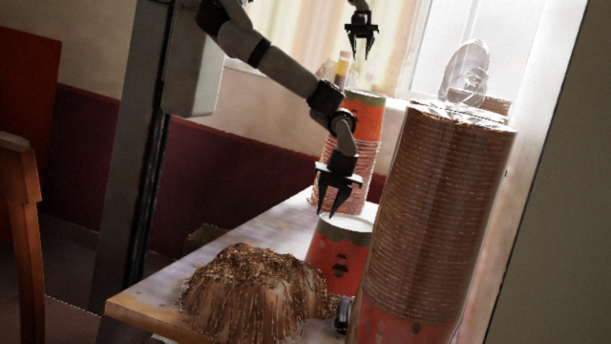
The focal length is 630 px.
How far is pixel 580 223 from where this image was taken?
535 mm

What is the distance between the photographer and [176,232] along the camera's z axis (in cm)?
293.2

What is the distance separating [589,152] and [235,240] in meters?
1.050

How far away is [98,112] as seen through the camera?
2968 millimetres

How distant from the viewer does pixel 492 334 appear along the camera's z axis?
1.882ft

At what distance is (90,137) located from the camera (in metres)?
3.001

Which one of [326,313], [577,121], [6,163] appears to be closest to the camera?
[577,121]

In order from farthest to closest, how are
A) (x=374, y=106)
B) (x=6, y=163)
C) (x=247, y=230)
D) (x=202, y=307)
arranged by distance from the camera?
(x=374, y=106) → (x=247, y=230) → (x=202, y=307) → (x=6, y=163)

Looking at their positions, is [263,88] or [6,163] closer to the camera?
[6,163]

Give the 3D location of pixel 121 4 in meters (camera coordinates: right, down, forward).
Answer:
(-0.833, -0.759, 2.858)

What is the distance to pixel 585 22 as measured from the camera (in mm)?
511

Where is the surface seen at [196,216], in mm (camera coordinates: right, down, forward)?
(-501, 203, 2889)

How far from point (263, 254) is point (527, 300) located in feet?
2.413

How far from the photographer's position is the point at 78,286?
8.750 feet

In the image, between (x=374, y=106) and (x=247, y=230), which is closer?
(x=247, y=230)

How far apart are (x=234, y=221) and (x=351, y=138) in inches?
64.77

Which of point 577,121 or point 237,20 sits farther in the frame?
point 237,20

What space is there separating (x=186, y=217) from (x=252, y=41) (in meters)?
1.779

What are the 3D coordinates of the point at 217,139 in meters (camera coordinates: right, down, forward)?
(-0.393, -0.142, 2.804)

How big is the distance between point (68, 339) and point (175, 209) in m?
1.485

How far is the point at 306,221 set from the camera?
1.759 metres

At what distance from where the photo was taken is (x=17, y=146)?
87.8cm

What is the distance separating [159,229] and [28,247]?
6.678 ft
